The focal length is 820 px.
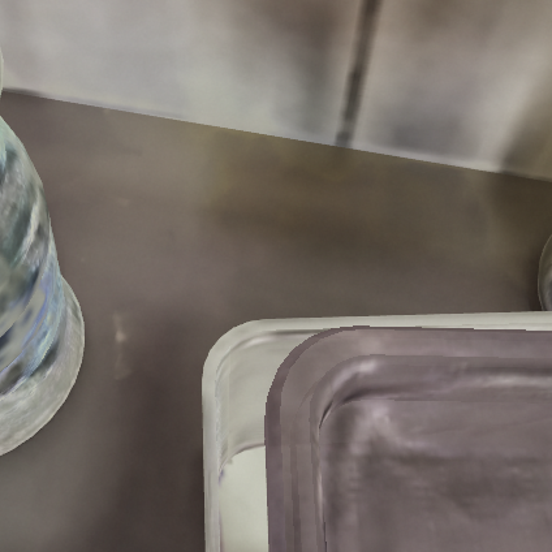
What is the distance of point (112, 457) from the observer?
0.288 m

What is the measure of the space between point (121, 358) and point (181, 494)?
5.6 centimetres

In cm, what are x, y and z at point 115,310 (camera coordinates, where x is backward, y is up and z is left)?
(-31.7, -1.3, 6.3)

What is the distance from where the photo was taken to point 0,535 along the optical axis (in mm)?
273

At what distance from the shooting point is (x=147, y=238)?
334 millimetres

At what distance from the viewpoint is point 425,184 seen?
1.168 ft

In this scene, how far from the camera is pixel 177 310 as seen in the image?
0.319m

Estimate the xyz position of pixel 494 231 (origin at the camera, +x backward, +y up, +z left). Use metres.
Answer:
(-0.346, 0.019, -0.089)

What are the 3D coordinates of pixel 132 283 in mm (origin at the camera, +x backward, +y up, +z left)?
(-323, -3, 58)

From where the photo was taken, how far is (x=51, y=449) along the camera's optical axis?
0.288 m

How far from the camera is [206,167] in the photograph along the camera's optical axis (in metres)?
0.354

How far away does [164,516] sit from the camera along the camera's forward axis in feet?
0.918

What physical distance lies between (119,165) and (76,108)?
3.9cm

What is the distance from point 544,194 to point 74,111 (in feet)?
0.683

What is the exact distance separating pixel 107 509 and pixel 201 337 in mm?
72

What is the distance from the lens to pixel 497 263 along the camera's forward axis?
33.8 centimetres

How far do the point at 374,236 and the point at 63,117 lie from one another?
0.486 feet
